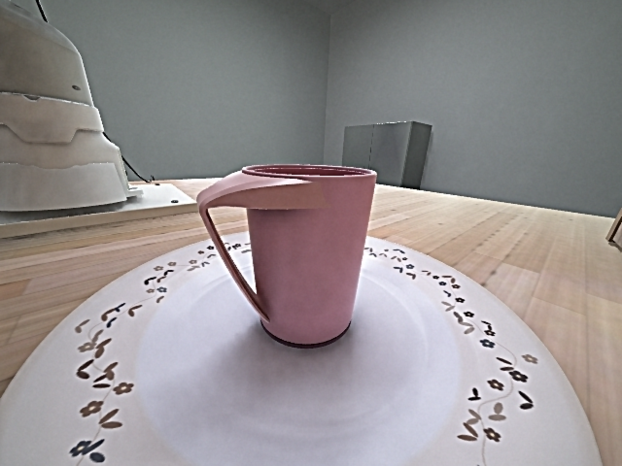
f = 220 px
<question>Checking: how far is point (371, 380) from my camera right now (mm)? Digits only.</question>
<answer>115</answer>
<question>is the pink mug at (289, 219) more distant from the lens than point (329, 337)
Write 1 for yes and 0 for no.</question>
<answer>0</answer>
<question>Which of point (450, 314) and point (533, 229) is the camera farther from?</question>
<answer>point (533, 229)</answer>
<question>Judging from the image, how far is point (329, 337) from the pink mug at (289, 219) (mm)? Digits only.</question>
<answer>78</answer>
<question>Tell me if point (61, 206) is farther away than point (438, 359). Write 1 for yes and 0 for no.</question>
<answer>1</answer>
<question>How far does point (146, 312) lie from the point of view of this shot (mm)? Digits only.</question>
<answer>142</answer>
